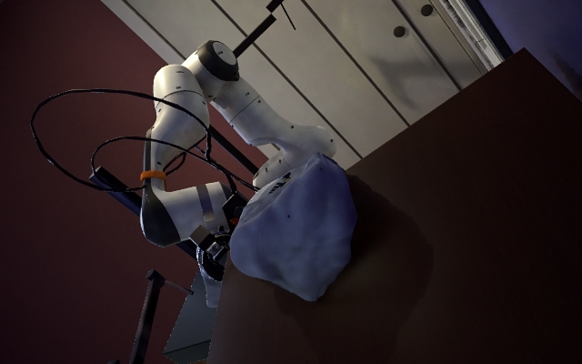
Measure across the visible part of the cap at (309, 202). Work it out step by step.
True span ≈ 13.4 cm
Edge pixels: (274, 283), (330, 158)
Span in pixels = √((330 − 274)² + (283 − 158)²) = 137 px
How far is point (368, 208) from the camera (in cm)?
48.2
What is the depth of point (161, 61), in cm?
231.1
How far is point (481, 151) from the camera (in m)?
0.421
